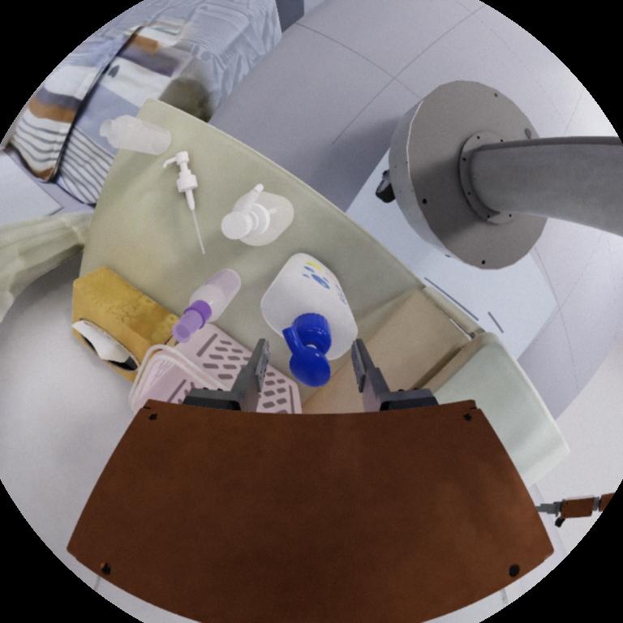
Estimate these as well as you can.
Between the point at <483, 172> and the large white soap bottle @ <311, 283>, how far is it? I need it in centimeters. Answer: 52.3 centimeters
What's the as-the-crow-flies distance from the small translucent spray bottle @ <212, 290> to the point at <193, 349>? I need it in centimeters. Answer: 8.6 centimeters
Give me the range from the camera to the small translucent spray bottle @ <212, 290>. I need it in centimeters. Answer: 23.8 centimeters
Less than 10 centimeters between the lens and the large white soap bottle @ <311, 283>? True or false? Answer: False
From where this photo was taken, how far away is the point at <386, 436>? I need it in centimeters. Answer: 8.0 centimeters
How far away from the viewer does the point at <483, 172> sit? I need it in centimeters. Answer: 39.0 centimeters
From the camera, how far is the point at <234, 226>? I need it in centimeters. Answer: 12.6 centimeters
